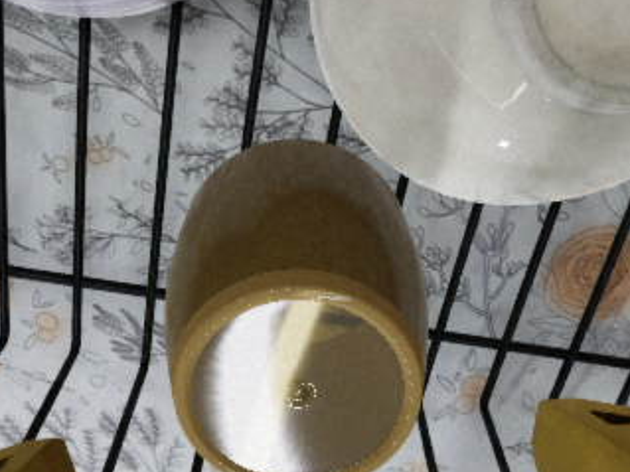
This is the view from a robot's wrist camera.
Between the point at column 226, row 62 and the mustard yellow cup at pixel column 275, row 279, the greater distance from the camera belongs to the point at column 226, row 62.
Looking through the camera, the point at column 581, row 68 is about 10.3 cm away.
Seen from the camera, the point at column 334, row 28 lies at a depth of 13.0 cm.
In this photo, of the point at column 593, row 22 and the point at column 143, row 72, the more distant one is the point at column 143, row 72.
